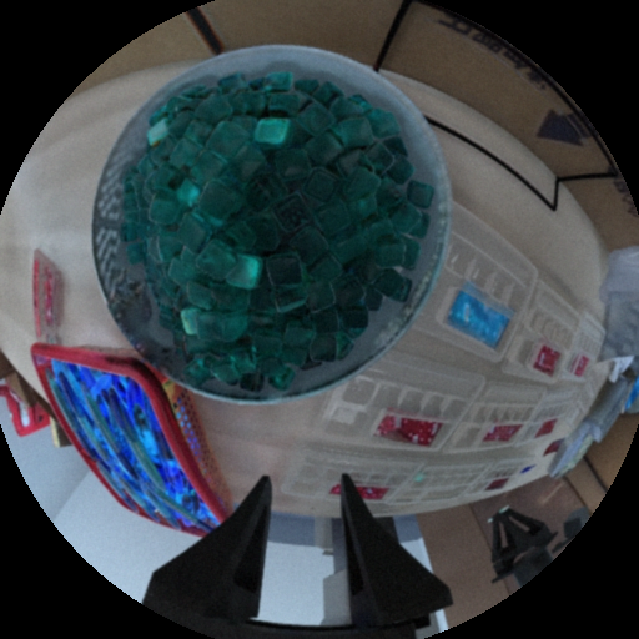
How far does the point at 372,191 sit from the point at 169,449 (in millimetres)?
240

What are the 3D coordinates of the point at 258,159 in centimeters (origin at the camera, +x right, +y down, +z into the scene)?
(-2.7, -7.2, 8.4)

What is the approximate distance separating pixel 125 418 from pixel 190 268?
12.8 cm

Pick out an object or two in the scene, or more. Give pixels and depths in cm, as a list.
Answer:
- dark green cubes (185, 174): 8.4 cm

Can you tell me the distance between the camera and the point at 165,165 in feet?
0.25

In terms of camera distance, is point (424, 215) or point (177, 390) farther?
point (177, 390)

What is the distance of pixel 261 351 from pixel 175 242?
0.08 metres

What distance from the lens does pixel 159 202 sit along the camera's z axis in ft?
0.27

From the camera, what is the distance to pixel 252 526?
0.06 metres

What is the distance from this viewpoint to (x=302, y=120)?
86mm

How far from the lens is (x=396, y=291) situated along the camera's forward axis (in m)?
0.13

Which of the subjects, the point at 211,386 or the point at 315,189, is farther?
the point at 211,386

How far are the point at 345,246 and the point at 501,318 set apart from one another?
168 millimetres

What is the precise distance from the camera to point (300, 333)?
126 millimetres

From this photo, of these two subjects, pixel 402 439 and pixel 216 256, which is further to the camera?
pixel 402 439

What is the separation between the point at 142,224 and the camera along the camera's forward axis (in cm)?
12.8

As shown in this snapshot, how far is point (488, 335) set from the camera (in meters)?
0.17

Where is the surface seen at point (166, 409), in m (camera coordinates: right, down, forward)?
(-0.100, 0.059, 0.121)
